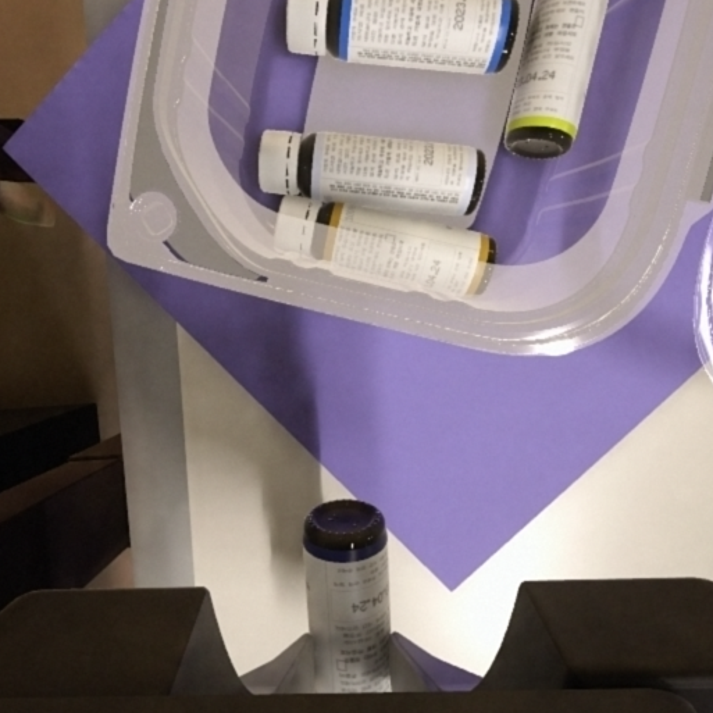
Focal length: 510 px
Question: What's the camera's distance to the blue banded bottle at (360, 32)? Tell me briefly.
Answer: Around 17.4cm.

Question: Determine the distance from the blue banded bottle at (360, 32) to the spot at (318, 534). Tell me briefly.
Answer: 16.3cm or so.

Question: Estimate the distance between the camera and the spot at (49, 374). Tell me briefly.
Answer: Around 91.2cm.

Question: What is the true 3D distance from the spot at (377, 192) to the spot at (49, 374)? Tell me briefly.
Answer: About 94.1cm, straight-line.

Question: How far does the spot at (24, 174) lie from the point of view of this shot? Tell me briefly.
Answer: About 25.4cm from the camera.

